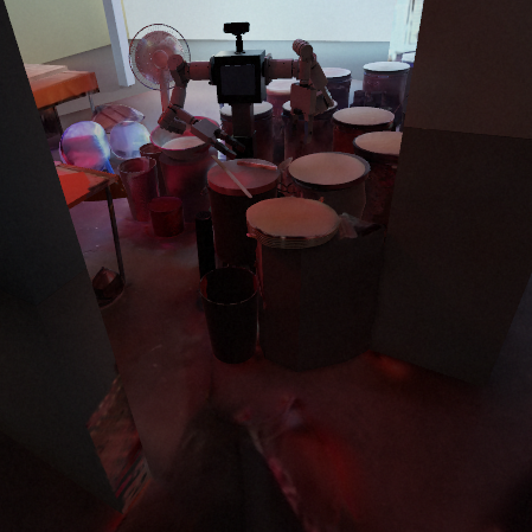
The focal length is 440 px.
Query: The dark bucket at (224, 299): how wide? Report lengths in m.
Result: About 0.25 meters
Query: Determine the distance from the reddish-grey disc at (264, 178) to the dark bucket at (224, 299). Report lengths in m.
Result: About 0.68 meters
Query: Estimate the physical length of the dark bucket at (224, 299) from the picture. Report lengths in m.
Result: About 0.50 meters
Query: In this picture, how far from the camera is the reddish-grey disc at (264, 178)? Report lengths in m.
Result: About 2.25 meters
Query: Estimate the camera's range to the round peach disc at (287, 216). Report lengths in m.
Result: About 1.90 meters
